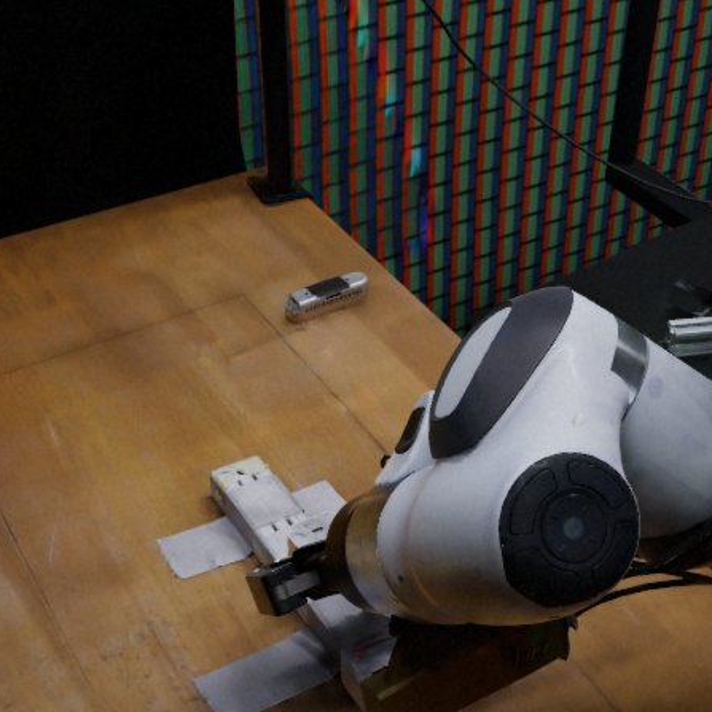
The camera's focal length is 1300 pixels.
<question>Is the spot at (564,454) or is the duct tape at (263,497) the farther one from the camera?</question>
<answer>The duct tape at (263,497)</answer>
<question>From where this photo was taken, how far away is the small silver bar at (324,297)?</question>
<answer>122.8 centimetres</answer>
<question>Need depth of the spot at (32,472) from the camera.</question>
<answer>106.4 centimetres</answer>
